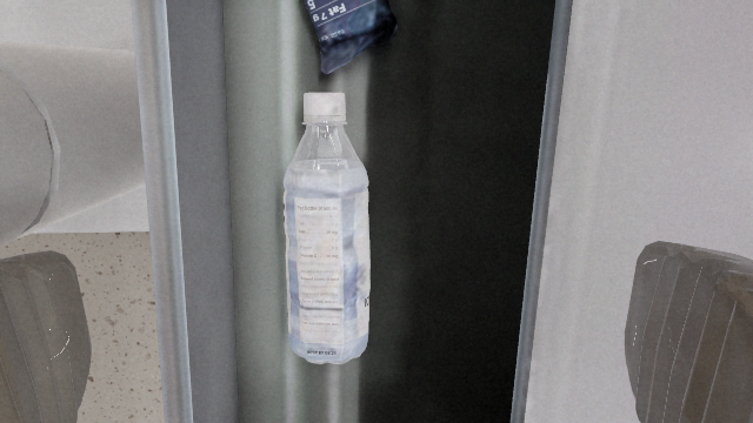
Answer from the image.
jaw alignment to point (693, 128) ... Right by 11.4 cm and up by 1.2 cm
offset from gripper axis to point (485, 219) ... Right by 9.4 cm and down by 11.0 cm
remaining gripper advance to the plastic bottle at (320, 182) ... 24.2 cm
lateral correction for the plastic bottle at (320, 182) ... Left
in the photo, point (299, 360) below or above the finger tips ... Below
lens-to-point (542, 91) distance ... 40.0 cm
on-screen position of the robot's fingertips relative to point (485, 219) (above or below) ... Below
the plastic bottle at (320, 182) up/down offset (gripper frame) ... Down by 5.8 cm
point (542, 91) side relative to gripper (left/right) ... Right
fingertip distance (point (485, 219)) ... 33.7 cm
